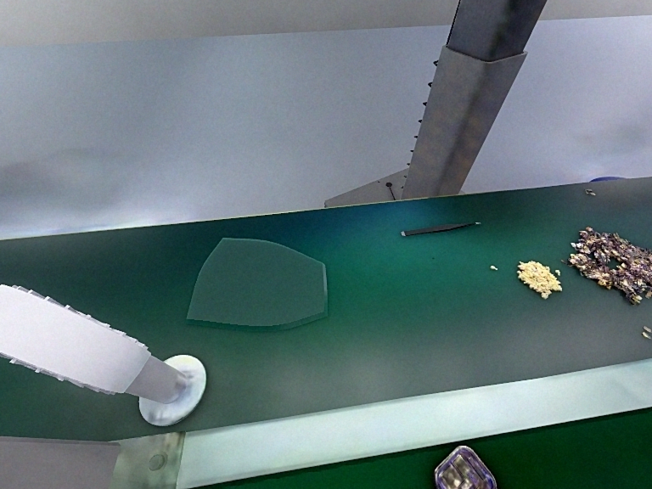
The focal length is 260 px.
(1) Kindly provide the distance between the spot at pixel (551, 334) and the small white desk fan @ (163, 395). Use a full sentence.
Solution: From the spot at pixel (551, 334) to the small white desk fan @ (163, 395) it is 43.3 cm.
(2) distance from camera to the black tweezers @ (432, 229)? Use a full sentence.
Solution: From where the picture was taken, the black tweezers @ (432, 229) is about 41.7 cm away.
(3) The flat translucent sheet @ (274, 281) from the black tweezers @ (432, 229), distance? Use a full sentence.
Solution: The distance of the flat translucent sheet @ (274, 281) from the black tweezers @ (432, 229) is about 25.7 cm.
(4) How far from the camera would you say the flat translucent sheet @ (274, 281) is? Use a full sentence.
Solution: Seen from the camera, the flat translucent sheet @ (274, 281) lies at a depth of 35.7 cm.
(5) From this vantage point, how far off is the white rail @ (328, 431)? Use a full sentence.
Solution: The distance from the camera to the white rail @ (328, 431) is 26.0 cm.
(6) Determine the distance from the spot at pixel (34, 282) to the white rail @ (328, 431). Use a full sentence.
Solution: The white rail @ (328, 431) lies at a distance from the spot at pixel (34, 282) of about 44.9 cm.
